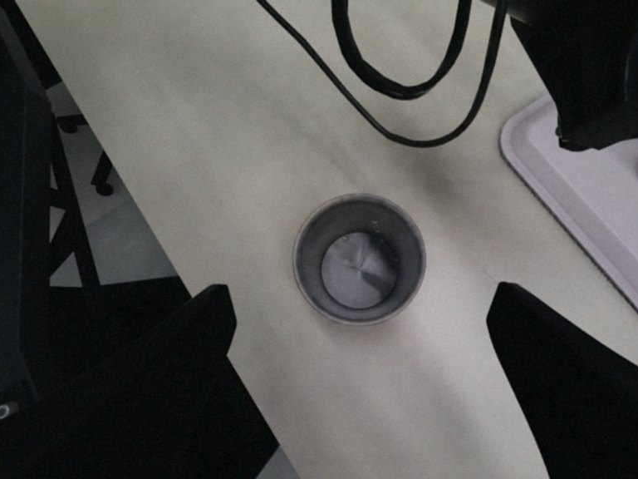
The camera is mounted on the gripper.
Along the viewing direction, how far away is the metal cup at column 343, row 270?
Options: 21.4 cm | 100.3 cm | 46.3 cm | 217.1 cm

21.4 cm

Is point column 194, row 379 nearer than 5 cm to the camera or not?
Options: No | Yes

No

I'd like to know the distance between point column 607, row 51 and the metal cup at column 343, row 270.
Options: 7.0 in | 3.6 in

7.0 in

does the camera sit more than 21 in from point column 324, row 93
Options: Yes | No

No

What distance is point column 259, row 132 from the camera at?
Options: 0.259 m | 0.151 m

0.259 m

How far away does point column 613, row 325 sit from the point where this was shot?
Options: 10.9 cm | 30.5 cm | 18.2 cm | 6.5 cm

18.2 cm

